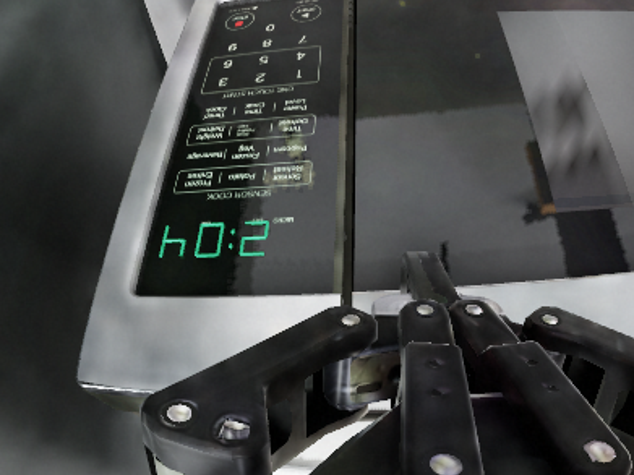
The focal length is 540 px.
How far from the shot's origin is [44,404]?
27.4cm

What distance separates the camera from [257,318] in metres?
0.181

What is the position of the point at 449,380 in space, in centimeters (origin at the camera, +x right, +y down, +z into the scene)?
(2.4, 2.6, 9.3)

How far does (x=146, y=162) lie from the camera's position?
0.757 feet

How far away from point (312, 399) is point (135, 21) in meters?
0.371

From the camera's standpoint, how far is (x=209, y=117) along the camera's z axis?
0.245 meters

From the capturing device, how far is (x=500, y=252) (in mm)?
186

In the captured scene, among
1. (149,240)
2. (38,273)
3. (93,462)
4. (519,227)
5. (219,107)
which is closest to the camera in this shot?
(519,227)

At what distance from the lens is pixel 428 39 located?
257 mm

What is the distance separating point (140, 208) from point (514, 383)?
0.558 ft

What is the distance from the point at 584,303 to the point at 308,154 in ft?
0.404

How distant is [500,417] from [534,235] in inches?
4.33

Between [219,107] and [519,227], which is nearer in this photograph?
[519,227]

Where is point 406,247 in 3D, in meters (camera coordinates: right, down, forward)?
(0.032, 0.004, 0.194)

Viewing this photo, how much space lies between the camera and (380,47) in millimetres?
259

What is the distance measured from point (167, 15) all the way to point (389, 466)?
406mm

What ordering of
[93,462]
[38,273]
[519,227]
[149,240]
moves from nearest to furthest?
[519,227]
[149,240]
[38,273]
[93,462]

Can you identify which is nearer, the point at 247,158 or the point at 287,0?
the point at 247,158

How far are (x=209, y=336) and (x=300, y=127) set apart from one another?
10.1cm

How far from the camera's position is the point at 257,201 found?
21.3cm

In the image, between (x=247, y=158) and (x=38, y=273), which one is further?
(x=38, y=273)

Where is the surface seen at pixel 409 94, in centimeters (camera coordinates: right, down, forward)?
(4.2, -6.5, 23.7)

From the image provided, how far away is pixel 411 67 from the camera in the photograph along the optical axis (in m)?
0.247
